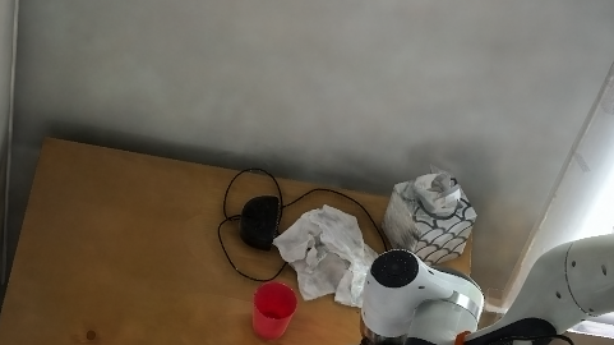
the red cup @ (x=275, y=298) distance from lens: 304 centimetres
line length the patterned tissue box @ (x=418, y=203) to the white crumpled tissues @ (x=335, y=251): 17 centimetres
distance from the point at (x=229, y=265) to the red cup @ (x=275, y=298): 12 centimetres
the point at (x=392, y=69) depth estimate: 303 centimetres
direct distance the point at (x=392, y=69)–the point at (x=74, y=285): 66 centimetres
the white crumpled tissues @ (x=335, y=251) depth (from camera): 308 centimetres
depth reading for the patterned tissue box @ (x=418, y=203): 309 centimetres
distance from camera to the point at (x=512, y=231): 336 centimetres
